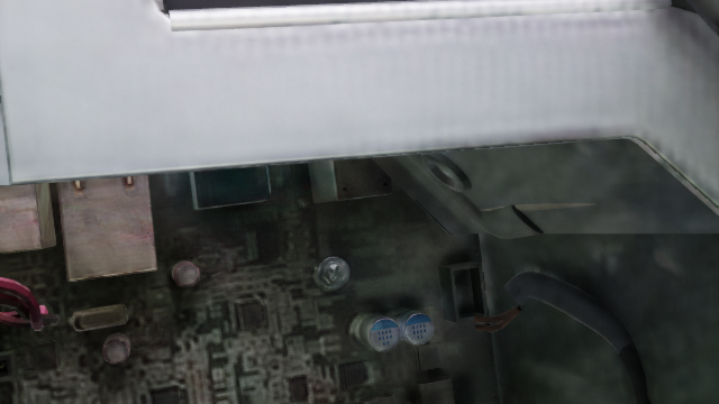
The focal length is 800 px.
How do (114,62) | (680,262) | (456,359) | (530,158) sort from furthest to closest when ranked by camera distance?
(456,359) > (680,262) > (530,158) > (114,62)

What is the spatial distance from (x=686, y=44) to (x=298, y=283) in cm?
13.7

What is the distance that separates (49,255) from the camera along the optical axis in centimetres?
17.5

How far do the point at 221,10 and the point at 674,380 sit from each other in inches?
4.45

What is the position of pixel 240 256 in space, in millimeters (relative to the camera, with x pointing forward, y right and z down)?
(186, -27, 13)

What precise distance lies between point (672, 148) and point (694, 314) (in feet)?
0.25

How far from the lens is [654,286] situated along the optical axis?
138 millimetres

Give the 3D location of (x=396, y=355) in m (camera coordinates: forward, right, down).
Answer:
(0.195, 0.009, 0.037)

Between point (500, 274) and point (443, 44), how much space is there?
146 mm

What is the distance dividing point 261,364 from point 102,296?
0.127ft

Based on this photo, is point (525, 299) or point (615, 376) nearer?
point (615, 376)

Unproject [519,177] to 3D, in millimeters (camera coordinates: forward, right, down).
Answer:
(116, 23, -3)

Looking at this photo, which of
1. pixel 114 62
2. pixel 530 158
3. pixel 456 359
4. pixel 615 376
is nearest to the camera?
pixel 114 62

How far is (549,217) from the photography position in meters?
0.12

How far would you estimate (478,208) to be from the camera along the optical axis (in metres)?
0.14

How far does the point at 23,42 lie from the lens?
48mm

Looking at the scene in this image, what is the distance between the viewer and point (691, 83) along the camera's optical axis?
0.203ft

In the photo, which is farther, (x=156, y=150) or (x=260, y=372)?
(x=260, y=372)

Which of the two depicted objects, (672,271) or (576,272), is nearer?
(672,271)

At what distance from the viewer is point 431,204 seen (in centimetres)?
15.7

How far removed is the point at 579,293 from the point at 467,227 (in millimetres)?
27

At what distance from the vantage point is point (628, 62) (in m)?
0.06

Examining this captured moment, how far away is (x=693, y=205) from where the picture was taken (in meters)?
0.09
